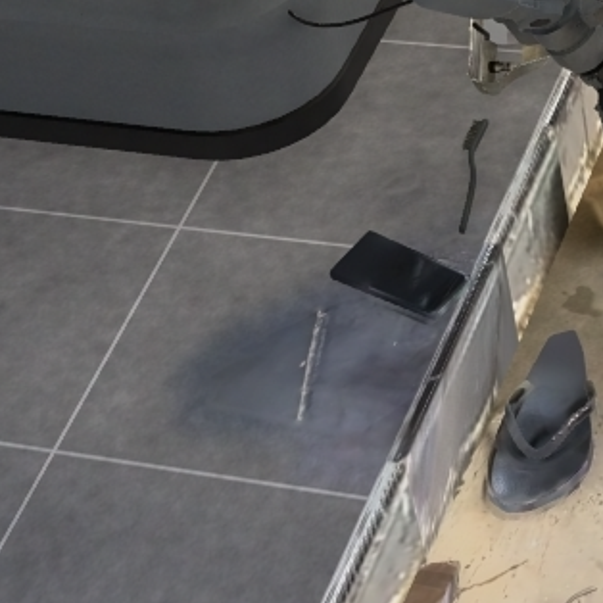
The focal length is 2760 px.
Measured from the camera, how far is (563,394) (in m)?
3.382

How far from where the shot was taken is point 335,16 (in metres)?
3.493

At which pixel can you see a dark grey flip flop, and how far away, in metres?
(557, 442), 3.297 metres

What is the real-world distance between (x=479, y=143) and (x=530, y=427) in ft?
1.292

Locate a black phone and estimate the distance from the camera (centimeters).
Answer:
[434,287], 332.2 centimeters

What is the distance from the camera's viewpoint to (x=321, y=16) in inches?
136.12

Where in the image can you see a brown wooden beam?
(436,598)

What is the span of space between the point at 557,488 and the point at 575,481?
2.9 centimetres

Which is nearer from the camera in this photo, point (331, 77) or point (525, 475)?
point (525, 475)

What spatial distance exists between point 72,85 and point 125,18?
135mm

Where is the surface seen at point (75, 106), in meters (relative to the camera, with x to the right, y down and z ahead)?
(-0.290, -0.251, 3.542)

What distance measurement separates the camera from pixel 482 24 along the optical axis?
3694 mm

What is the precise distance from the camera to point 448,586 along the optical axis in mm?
3175

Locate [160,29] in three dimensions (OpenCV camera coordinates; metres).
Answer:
(-0.175, -0.337, 3.413)

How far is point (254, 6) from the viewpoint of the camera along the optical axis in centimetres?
340.7

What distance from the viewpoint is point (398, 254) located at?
11.081 feet

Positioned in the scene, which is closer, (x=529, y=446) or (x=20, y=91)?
(x=529, y=446)

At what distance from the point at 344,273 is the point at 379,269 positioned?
4.3cm

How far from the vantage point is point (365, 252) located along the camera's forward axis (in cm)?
339.1
